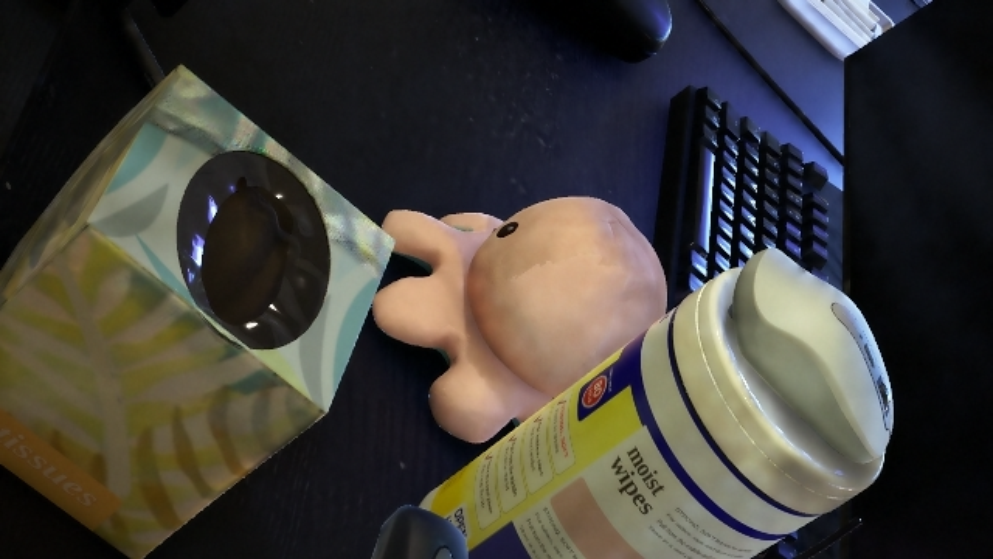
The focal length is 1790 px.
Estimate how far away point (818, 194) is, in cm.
130.9
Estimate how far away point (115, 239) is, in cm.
63.8
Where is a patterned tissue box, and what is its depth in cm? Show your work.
Location: (227, 270)
Endpoints: (37, 492), (305, 164)
Apparent span = sqrt((305 - 37)^2 + (492 - 164)^2) = 424 px
Physical span: about 17.0 cm
Distance from the camera = focal length * physical span / apparent span = 1790 * 17.0 / 424 = 71.8 cm
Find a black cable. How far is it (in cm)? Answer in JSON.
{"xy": [798, 112], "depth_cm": 144.8}
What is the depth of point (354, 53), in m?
1.05
